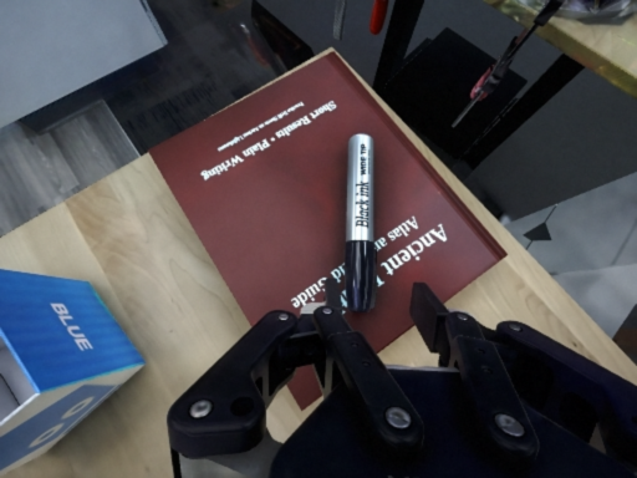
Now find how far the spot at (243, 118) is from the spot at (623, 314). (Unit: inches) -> 34.8
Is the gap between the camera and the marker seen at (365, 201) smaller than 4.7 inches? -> no
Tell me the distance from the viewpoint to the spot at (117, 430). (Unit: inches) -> 8.6
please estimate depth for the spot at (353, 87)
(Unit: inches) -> 10.2
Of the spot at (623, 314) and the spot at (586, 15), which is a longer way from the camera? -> spot at (623, 314)
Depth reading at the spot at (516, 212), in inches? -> 48.0
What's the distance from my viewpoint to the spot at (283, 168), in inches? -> 9.4
